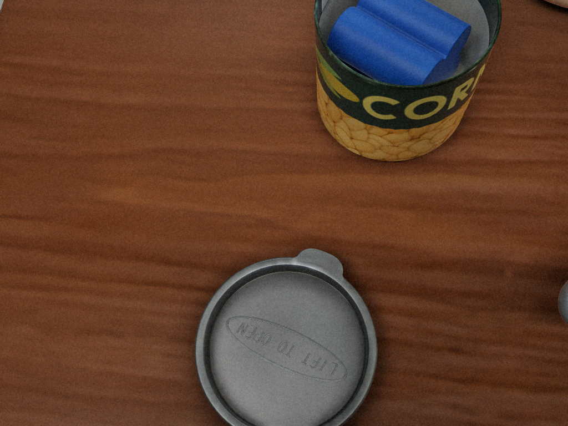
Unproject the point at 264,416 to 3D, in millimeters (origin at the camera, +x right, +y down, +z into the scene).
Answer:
(-7, 72, 200)

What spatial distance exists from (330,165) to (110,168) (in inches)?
3.71

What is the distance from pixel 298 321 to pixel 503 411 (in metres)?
0.08

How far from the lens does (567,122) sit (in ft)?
0.77

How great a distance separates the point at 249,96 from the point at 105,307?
0.355 feet

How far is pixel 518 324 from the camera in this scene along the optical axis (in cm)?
20.7

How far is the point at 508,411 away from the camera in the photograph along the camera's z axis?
197 millimetres

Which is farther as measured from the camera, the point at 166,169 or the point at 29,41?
the point at 29,41

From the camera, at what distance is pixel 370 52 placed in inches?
7.97

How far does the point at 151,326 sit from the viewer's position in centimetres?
21.7

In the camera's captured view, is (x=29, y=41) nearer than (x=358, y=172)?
No

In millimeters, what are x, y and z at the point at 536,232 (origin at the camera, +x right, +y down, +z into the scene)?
(98, 8, 219)

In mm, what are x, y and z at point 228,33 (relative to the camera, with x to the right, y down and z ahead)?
(-26, -84, 265)

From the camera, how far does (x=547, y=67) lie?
0.805ft

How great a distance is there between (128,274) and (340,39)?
0.12 m

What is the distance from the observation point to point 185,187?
23.7 centimetres

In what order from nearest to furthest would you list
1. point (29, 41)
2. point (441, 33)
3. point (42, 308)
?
point (441, 33), point (42, 308), point (29, 41)

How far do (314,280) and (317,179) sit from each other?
43 millimetres

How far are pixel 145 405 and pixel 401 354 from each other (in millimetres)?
95

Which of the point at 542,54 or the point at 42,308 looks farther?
the point at 542,54

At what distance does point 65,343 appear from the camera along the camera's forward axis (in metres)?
0.22

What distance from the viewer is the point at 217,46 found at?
262mm

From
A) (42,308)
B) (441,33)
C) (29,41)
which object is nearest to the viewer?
(441,33)
